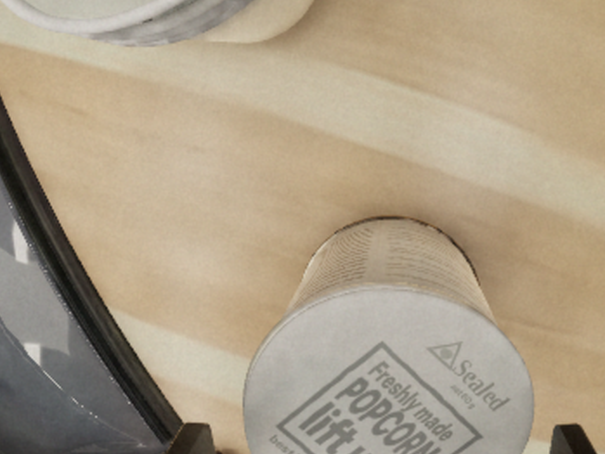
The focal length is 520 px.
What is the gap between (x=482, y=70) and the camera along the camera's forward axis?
7.24 inches

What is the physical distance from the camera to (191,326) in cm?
22.8

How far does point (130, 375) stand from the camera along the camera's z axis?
0.235 metres

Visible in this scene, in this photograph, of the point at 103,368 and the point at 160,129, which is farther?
the point at 103,368

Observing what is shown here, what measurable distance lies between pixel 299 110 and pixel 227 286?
0.080m

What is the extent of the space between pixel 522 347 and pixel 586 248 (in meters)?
0.051

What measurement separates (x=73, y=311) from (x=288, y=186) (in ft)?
0.395

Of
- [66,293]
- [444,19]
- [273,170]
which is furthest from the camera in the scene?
[66,293]

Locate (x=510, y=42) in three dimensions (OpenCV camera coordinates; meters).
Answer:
(0.078, -0.073, 0.180)

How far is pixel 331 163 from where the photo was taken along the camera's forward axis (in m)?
0.202

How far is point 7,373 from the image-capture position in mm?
243

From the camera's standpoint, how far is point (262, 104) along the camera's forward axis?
20.1cm

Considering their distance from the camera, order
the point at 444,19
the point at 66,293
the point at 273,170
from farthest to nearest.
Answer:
the point at 66,293 > the point at 273,170 > the point at 444,19

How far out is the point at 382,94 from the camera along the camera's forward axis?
0.632 ft

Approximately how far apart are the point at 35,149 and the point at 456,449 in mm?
217

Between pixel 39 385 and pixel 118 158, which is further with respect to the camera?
pixel 39 385

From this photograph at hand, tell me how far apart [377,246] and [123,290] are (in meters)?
0.130

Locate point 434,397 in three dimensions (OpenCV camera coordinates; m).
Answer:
(0.033, 0.044, 0.123)

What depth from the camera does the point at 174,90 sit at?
20.6 centimetres

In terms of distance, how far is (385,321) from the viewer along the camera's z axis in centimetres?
11.9

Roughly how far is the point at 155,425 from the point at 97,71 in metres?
0.167

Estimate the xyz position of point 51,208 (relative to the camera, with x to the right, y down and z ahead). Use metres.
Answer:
(-0.120, -0.009, 0.226)

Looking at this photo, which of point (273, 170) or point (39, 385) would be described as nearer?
point (273, 170)
